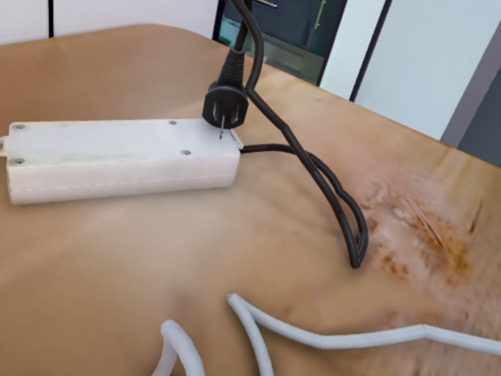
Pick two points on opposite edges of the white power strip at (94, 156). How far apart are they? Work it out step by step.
Actual size ~ 15.9 cm
Edge pixels: (7, 164), (242, 143)
Size in pixels = sqrt((242 - 7)**2 + (164 - 143)**2) = 236 px
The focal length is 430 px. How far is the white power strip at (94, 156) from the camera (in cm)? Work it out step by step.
Distance = focal length * actual size / size in pixels = 430 * 15.9 / 236 = 29.0 cm
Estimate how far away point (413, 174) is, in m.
0.409
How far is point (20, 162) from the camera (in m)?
0.268
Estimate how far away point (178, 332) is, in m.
0.156
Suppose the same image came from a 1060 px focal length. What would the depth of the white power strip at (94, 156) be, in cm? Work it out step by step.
Distance = focal length * actual size / size in pixels = 1060 * 15.9 / 236 = 71.4 cm
